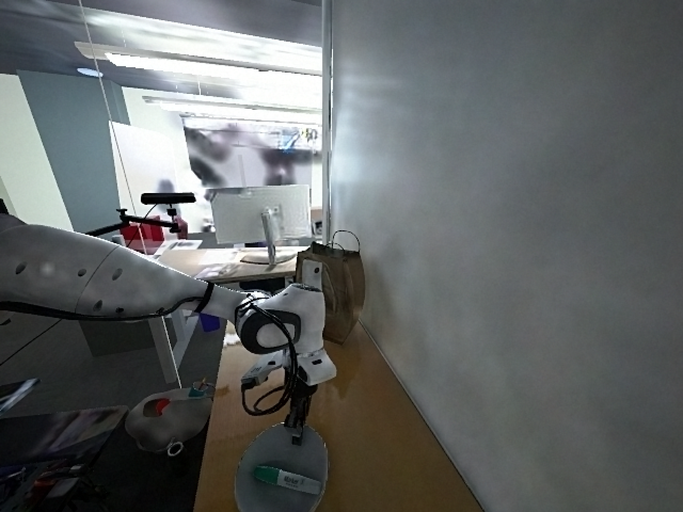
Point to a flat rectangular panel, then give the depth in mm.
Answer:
(20, 389), 751 mm

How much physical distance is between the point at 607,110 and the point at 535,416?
43.5 centimetres

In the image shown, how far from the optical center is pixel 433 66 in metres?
0.53

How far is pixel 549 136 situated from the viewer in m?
0.34

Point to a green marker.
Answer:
(303,484)

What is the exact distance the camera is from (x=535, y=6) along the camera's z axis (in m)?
0.34

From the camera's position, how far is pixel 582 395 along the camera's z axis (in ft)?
1.06

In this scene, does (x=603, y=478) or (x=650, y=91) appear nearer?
(x=650, y=91)

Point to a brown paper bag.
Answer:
(340, 310)

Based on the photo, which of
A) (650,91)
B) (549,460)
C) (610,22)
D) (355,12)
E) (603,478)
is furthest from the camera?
(355,12)

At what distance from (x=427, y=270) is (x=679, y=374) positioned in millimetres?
395

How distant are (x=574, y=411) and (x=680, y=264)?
227 mm

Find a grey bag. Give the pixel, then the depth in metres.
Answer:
(190, 416), 1.350 metres

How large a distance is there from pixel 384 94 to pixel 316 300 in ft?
2.15

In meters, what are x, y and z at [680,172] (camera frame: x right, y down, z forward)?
(0.327, -0.081, 0.234)

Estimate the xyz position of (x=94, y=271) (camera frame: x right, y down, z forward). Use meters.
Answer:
(-0.324, 0.020, 0.318)

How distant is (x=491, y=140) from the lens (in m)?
0.42

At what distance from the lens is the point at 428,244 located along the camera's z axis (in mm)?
599

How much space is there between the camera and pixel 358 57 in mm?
892

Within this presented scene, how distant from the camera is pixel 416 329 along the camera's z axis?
67.5cm

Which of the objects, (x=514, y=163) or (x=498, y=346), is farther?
(x=498, y=346)
